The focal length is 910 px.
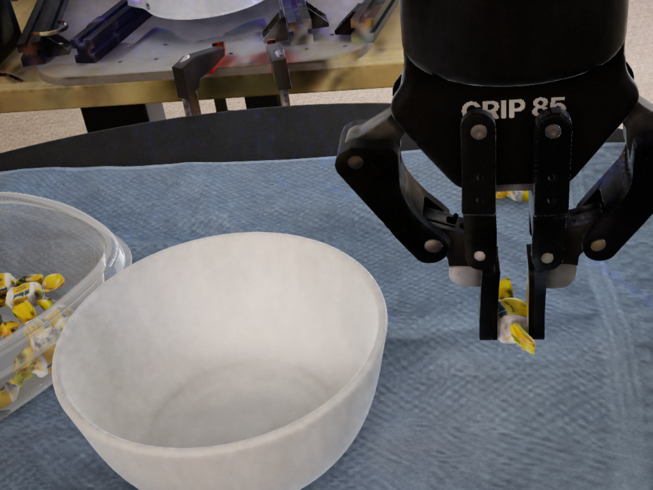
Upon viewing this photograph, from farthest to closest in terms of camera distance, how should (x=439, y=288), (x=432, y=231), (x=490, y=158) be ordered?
(x=439, y=288)
(x=432, y=231)
(x=490, y=158)

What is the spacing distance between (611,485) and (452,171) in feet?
0.611

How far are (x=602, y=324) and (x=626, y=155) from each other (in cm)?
19.2

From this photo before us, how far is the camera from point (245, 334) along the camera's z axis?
20.07 inches

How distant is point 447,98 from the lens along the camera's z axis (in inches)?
12.44

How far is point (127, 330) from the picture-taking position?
481 mm

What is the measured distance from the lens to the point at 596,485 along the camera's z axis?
0.422 meters

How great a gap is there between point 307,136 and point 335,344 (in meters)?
0.301

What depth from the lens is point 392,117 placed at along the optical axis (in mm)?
330

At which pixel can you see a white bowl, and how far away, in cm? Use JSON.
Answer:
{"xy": [157, 369], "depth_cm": 49.3}

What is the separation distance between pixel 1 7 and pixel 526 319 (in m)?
0.829

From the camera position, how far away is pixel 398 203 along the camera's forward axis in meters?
0.341

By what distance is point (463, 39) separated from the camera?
0.917 feet

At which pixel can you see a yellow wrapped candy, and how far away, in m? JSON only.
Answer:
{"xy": [28, 312], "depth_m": 0.563}

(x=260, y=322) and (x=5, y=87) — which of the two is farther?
(x=5, y=87)

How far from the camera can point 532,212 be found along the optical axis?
340 mm

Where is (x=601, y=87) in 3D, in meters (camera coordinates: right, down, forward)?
(0.093, -0.053, 0.307)

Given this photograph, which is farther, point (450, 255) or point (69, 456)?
point (69, 456)

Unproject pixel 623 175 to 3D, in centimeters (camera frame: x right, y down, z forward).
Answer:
(11.0, -2.6, 33.7)
